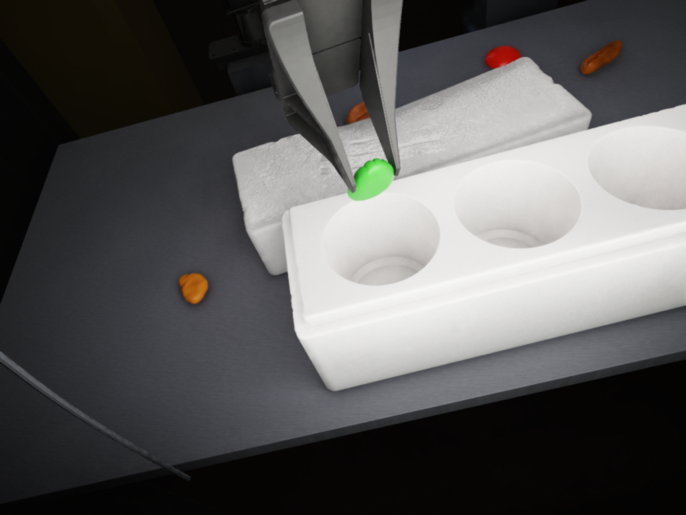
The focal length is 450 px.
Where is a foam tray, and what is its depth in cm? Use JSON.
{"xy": [500, 245], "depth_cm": 47.3}
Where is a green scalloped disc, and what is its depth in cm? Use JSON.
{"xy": [380, 175], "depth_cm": 30.7}
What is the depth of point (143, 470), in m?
0.429
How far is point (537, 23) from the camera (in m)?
0.756
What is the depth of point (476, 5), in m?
0.888
